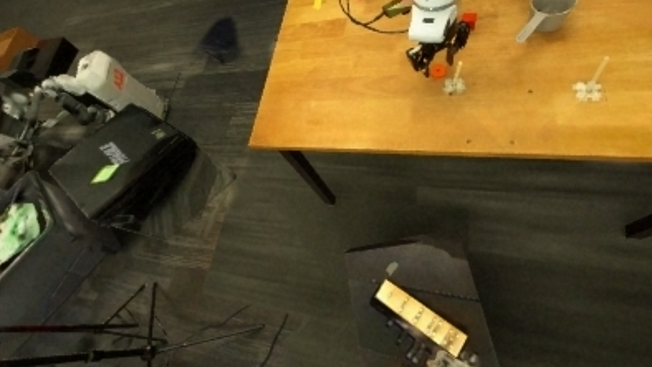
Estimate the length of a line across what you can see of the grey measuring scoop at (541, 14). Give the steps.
Real size ≈ 7.8 cm
Edge pixels: (529, 6), (559, 26)
Apparent size = √((559 - 529)² + (26 - 6)²) = 36 px
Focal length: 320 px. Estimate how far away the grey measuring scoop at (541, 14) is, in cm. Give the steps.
Distance from the camera = focal length · real size / apparent size = 320 · 7.8 / 36 = 69.3 cm
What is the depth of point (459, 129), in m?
0.721
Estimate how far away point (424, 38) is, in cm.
60.4
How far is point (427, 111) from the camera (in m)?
0.765
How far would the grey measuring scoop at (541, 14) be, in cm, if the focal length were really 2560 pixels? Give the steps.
Distance from the camera = focal length · real size / apparent size = 2560 · 7.8 / 36 = 554.7 cm
